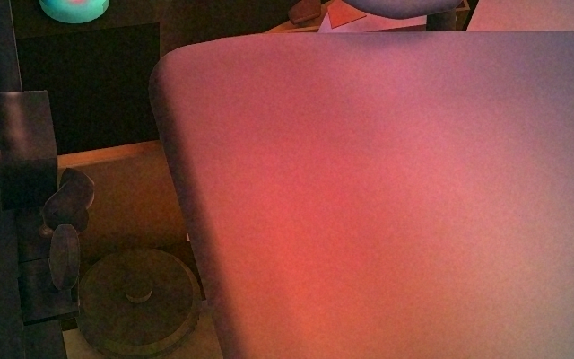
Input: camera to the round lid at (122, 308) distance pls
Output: Approx. 85.8 centimetres.
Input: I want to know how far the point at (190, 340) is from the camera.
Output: Approx. 87.7 centimetres.
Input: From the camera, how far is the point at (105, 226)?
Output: Approx. 88.0 centimetres.
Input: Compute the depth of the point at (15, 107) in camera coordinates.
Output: Approx. 36.5 centimetres.
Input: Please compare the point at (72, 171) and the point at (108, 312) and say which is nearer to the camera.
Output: The point at (72, 171).
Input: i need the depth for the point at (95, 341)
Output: Approx. 85.2 centimetres.
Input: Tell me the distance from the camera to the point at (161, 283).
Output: Approx. 88.3 centimetres.
